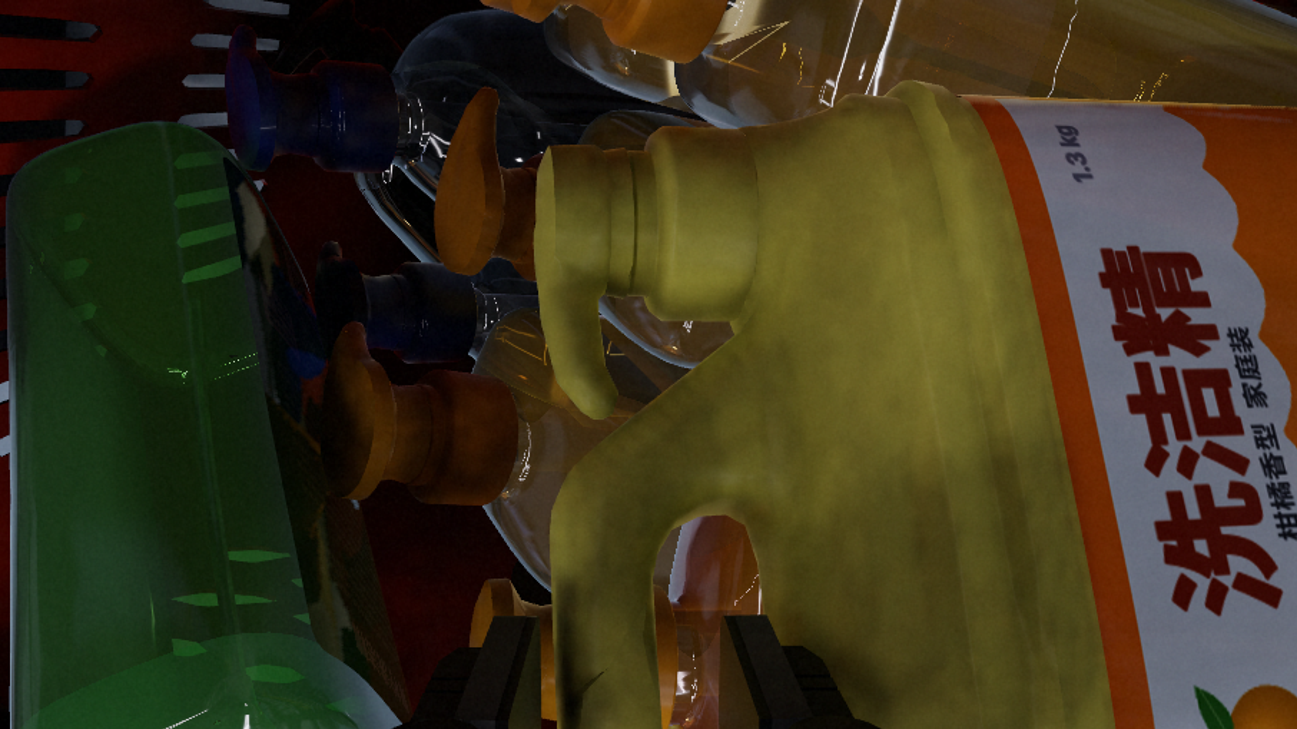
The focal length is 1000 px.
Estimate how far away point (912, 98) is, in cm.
17.3
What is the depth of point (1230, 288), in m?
0.161
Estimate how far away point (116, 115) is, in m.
0.333
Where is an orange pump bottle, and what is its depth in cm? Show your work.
Pixel: (480, 201)
Edges: (484, 266), (494, 89)
Span in the image = √((494 - 484)² + (266 - 89)²) = 177 px
Physical span ≈ 4.7 cm
Distance = focal length · physical span / span in the image = 1000 · 4.7 / 177 = 26.6 cm
